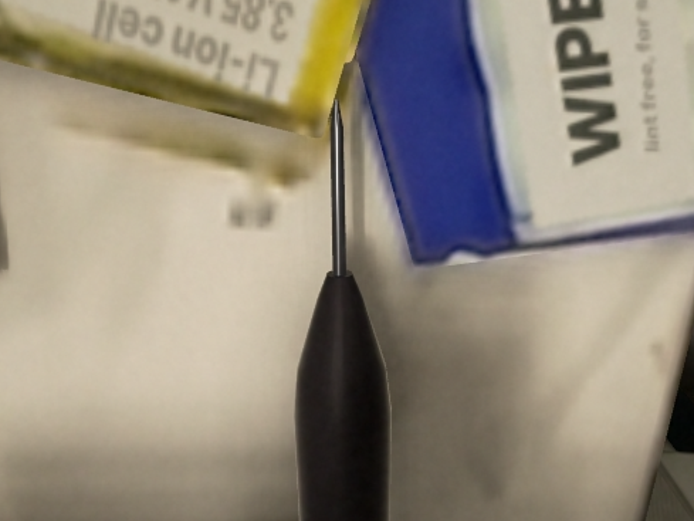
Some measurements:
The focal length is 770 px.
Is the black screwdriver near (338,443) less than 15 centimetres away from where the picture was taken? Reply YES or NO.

YES.

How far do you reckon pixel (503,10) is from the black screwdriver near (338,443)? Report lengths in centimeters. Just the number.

6.5

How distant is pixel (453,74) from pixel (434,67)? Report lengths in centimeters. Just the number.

0.3

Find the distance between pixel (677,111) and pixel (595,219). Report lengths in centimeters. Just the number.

1.9

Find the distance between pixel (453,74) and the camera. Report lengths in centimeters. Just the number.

11.1

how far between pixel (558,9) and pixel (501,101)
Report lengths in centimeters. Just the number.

1.4

